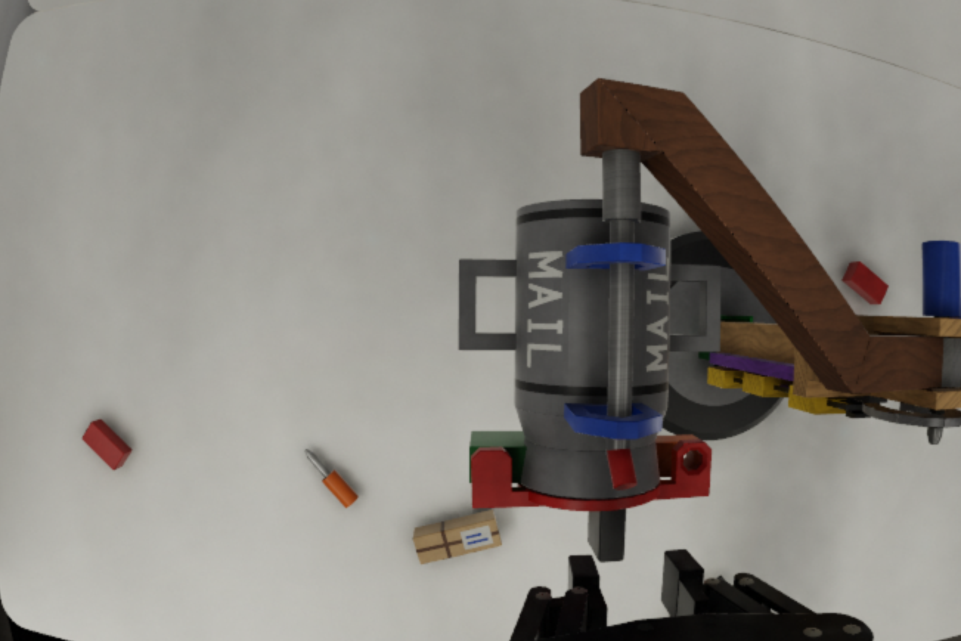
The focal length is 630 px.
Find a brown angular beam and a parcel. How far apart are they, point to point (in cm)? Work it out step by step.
Brown angular beam: at (634, 135), depth: about 16.6 cm
Parcel: at (471, 538), depth: about 45.4 cm
Offset across the image: about 21.0 cm
Depth offset = 45.4 - 16.6 = 28.8 cm
Straight-line distance = sqrt(offset across the image^2 + depth offset^2) = sqrt(21.0^2 + 28.8^2) = 35.6 cm
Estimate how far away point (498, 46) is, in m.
0.46
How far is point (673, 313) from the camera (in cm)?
44.5
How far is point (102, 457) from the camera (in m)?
0.43
